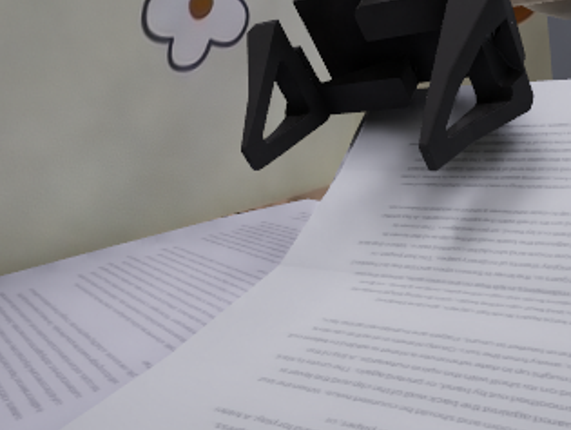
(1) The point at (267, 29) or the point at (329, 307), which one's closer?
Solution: the point at (329, 307)
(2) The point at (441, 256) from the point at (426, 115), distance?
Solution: 5.6 cm
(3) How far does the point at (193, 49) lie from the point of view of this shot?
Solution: 45.6 cm
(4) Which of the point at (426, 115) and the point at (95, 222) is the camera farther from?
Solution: the point at (95, 222)
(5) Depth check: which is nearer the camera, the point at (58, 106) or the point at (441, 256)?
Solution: the point at (441, 256)
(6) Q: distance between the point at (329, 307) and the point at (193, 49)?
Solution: 27.5 cm
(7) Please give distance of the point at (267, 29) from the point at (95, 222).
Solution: 18.6 cm
